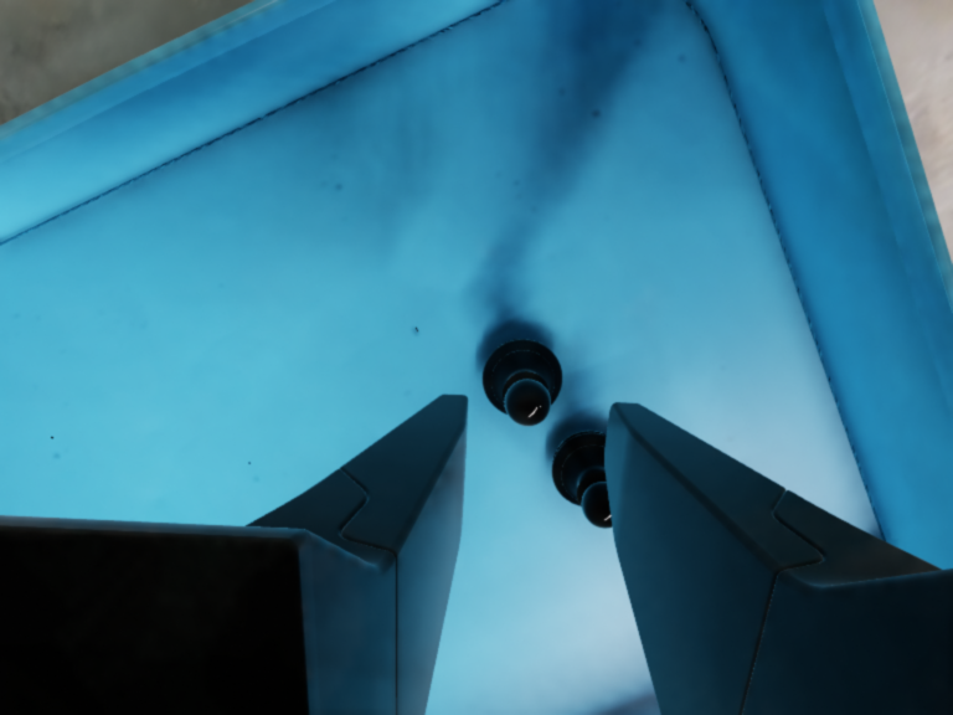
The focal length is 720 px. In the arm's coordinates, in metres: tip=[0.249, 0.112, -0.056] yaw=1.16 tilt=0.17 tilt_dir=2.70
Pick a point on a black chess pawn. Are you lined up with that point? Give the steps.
Black chess pawn: pixel (508, 373)
Where the gripper would land: (530, 409)
Gap right in the image ≈ -0.003 m
Gap up in the image ≈ 0.003 m
Image right, in the arm's axes = (cos(yaw), sin(yaw)) = (cos(1.16), sin(1.16)) = (0.399, 0.917)
Image up, in the arm's axes = (-sin(yaw), cos(yaw)) = (-0.917, 0.399)
Move = gap right × image right + gap up × image up = -0.003 × (0.399, 0.917) + 0.003 × (-0.917, 0.399) = (-0.004, -0.002) m
Goal = tip + move = (0.249, 0.112) + (-0.004, -0.002) = (0.245, 0.110) m
Length of the move = √((-0.004)² + (-0.002)²) = 0.004 m
Lined up (within 0.02 m)? 0.004 < 0.02, so yes
